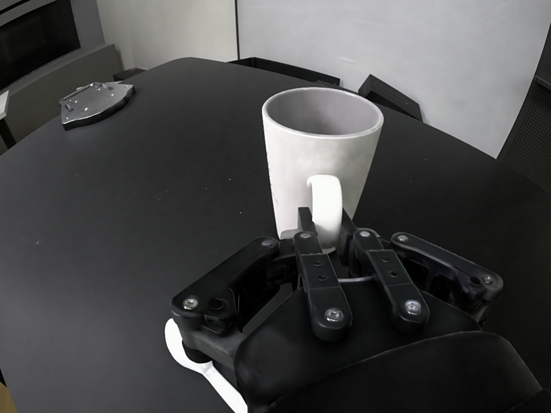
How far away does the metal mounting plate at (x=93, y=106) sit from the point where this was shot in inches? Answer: 18.1
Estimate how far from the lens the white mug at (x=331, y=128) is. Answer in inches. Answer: 8.8
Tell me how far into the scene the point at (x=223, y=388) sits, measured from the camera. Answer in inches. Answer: 6.4
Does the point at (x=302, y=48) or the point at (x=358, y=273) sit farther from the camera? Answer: point at (x=302, y=48)
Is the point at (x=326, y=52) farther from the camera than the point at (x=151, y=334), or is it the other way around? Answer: point at (x=326, y=52)
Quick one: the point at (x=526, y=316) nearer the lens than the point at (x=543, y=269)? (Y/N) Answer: Y
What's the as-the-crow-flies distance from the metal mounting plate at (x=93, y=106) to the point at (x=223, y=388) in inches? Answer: 22.8
